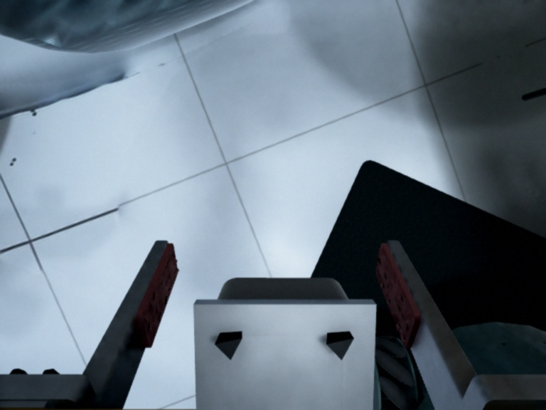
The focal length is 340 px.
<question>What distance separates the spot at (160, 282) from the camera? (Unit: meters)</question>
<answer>0.127</answer>
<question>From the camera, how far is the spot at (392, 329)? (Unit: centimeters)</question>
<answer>66.7</answer>
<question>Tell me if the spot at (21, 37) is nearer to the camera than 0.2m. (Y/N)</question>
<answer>N</answer>
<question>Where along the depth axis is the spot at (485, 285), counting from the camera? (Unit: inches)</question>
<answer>26.1</answer>
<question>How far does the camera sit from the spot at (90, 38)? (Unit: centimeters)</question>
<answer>41.8</answer>
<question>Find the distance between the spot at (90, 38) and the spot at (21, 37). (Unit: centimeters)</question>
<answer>7.2</answer>
